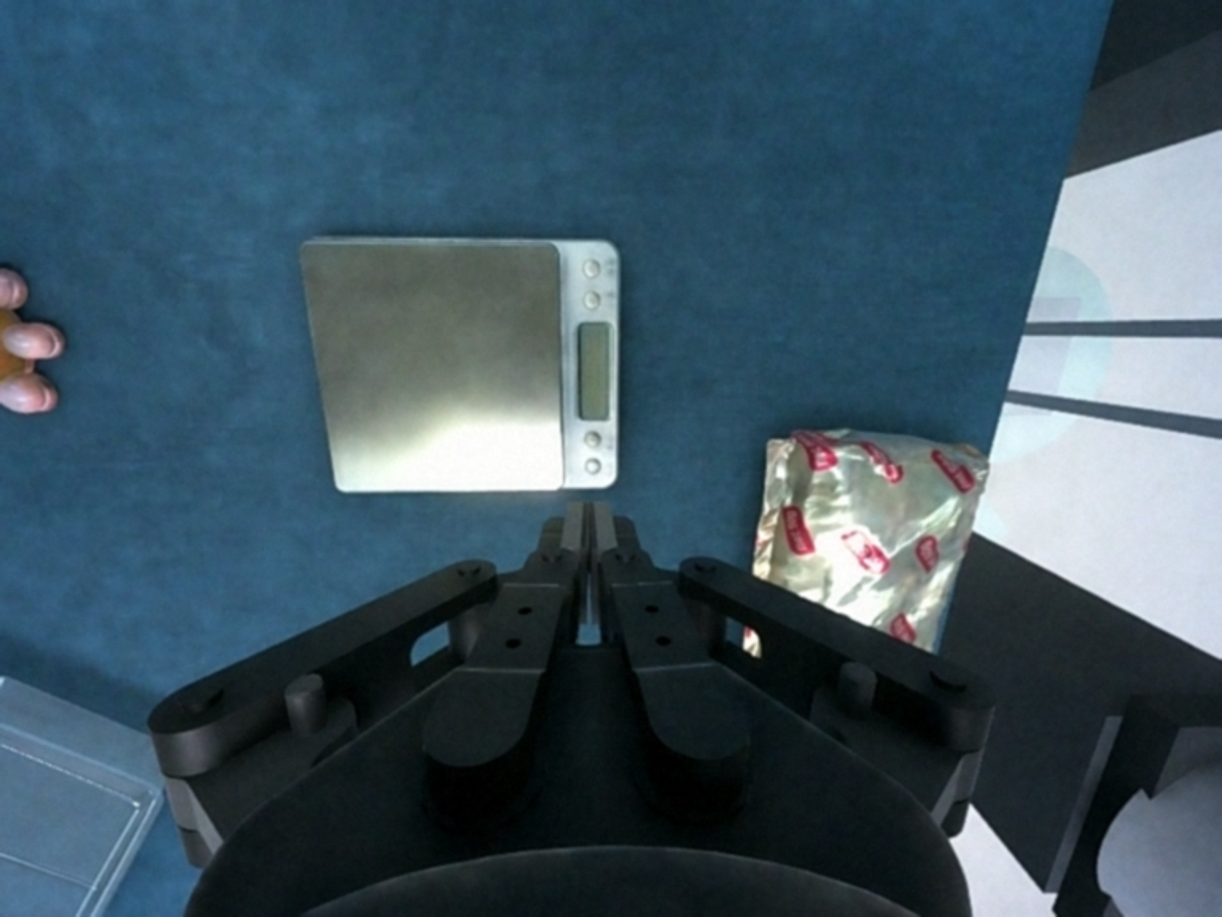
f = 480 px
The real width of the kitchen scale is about 5 in.
